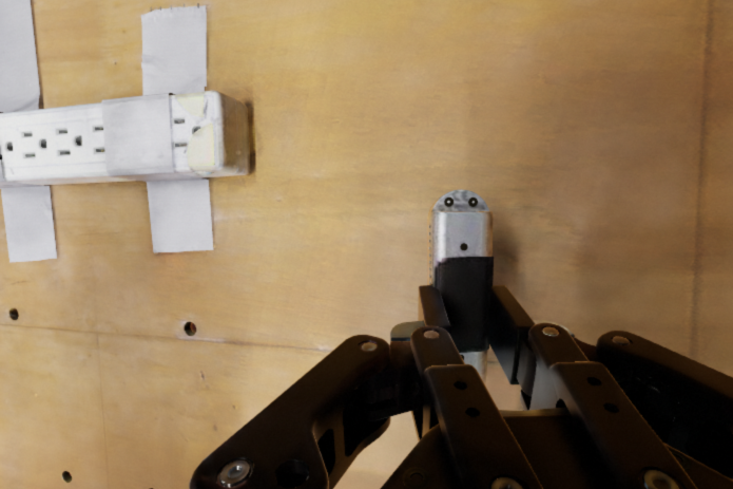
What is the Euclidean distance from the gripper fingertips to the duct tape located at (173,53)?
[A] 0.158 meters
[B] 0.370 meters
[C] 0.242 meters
C
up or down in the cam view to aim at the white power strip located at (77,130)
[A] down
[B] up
B
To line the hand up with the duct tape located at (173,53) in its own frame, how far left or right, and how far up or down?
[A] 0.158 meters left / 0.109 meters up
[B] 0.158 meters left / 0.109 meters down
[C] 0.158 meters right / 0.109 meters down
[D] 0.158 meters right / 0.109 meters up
A
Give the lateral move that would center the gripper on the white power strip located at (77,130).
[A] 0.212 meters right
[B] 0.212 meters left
B
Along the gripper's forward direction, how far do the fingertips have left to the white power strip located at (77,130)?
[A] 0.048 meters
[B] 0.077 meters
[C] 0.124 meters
C
